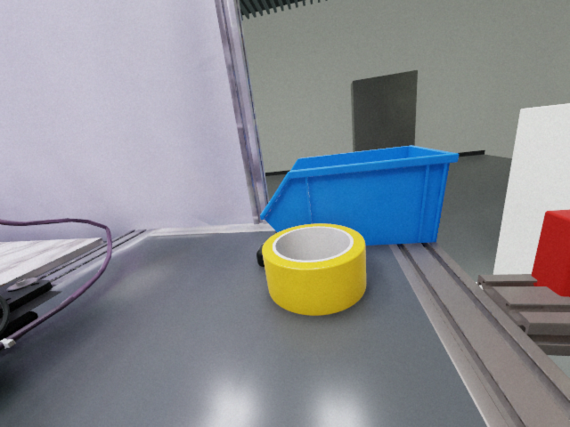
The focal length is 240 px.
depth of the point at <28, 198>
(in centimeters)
approximately 55.9 centimetres
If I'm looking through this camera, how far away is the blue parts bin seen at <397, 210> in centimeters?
approximately 30.0 centimetres
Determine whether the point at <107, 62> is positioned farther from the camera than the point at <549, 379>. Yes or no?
yes
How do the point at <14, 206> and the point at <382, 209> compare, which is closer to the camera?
the point at <382, 209>
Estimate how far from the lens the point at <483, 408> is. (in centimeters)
approximately 13.1 centimetres
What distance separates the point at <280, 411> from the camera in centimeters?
approximately 14.2 centimetres
